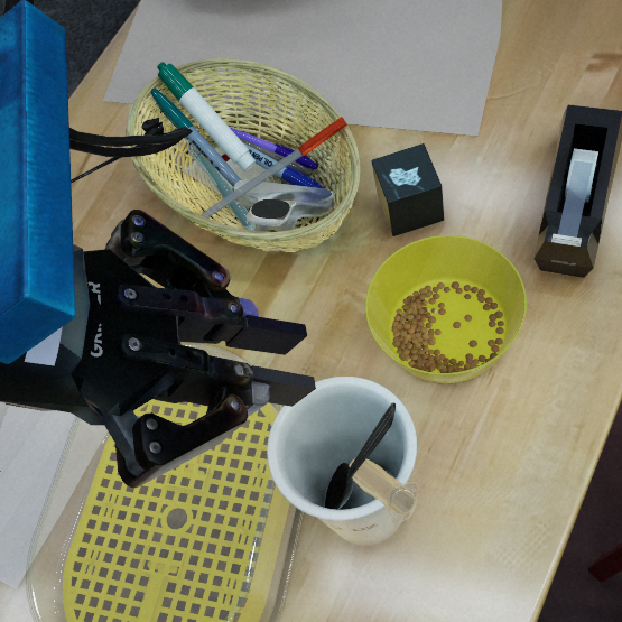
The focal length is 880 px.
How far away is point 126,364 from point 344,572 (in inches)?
12.38

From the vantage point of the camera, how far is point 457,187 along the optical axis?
2.528ft

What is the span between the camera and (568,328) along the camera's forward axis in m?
0.690

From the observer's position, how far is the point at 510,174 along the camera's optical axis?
76.8 cm

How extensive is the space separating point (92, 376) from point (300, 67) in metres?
0.569

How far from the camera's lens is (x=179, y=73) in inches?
31.20

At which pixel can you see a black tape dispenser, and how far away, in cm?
(568,240), 65.1 cm

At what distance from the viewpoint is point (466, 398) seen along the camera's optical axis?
0.677 meters

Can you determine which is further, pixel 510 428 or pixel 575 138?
pixel 575 138

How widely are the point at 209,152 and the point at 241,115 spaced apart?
3.26 inches

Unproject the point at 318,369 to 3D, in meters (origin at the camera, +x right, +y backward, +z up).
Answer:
(0.006, -0.710, -0.047)

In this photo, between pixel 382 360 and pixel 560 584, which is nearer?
pixel 382 360

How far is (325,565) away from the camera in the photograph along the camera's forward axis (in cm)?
63.4

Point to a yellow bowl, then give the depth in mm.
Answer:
[502,275], 688 mm

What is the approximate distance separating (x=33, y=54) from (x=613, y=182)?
1.823 feet

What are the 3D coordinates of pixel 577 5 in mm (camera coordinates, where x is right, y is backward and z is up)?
(254, -847, 292)

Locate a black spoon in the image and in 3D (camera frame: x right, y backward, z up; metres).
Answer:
(340, 480), at (0.021, -0.630, -0.121)

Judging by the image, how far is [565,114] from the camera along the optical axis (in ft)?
2.367

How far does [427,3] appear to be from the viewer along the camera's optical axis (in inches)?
34.62

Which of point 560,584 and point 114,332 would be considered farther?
point 560,584
